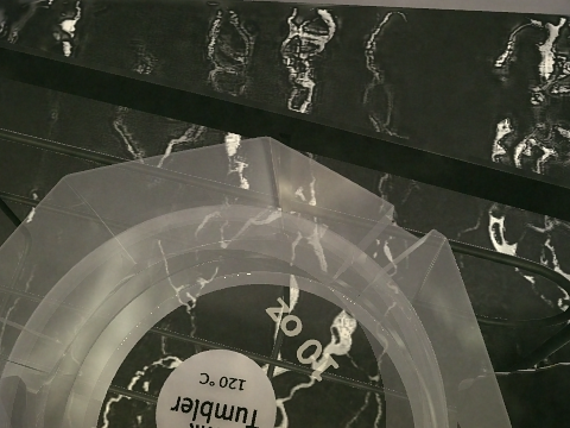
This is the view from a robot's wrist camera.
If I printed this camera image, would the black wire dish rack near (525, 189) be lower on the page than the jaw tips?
no
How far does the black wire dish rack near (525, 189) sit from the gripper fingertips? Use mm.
78 millimeters
